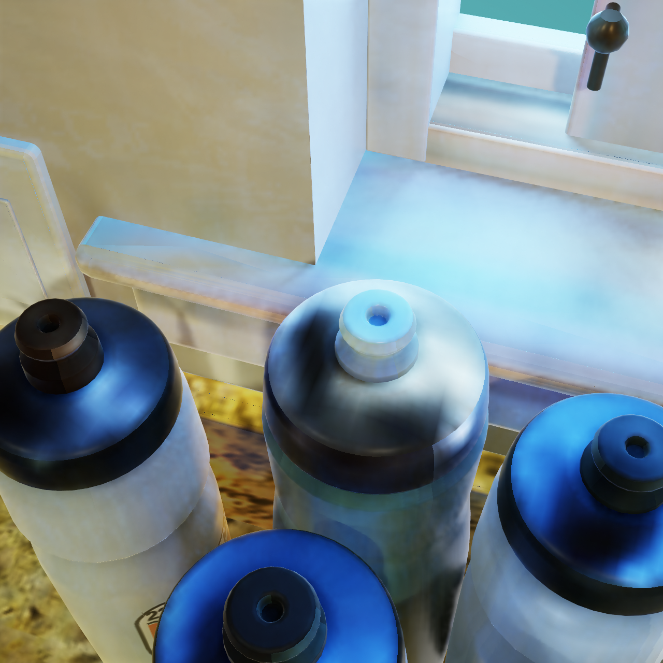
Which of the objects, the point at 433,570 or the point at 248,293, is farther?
the point at 248,293

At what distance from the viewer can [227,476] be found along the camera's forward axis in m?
0.467

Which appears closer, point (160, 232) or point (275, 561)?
point (275, 561)

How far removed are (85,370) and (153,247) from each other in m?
0.084

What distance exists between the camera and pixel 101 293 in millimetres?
414

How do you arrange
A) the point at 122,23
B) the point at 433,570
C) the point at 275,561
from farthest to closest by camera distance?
the point at 433,570
the point at 122,23
the point at 275,561

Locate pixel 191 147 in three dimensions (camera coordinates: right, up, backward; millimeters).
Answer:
(-47, 62, -325)

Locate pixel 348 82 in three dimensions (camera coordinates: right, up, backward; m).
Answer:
(0.006, 0.087, -0.336)

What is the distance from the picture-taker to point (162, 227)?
1.194 ft

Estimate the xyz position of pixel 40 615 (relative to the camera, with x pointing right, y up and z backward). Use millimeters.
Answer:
(-145, -141, -477)

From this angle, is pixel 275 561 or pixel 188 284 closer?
pixel 275 561

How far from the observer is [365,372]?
259mm

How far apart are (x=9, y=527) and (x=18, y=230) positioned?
195mm

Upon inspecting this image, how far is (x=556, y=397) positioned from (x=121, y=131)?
177 mm

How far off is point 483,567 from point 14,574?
0.285 meters

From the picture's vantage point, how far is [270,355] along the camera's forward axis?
0.275 metres

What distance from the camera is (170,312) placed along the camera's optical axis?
371 mm

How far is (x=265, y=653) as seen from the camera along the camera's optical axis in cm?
22.5

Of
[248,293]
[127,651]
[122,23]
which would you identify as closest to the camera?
[122,23]

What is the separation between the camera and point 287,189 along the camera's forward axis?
0.326 m

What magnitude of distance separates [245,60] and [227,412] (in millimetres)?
184

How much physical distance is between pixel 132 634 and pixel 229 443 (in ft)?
0.312

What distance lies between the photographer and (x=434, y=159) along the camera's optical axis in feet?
1.255
